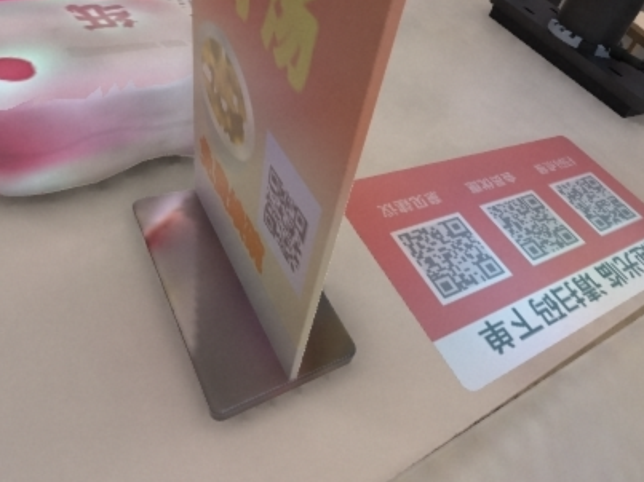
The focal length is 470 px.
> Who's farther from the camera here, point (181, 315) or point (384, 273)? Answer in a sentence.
Between point (181, 315) and point (384, 273), the object deeper in the scene is point (384, 273).
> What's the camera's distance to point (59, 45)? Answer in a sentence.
The depth at point (59, 45) is 192 mm.
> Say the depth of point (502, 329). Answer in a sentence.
From the lens, point (502, 329) is about 195 mm away.
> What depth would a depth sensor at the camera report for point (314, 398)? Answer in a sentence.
Point (314, 398) has a depth from the camera of 165 mm.
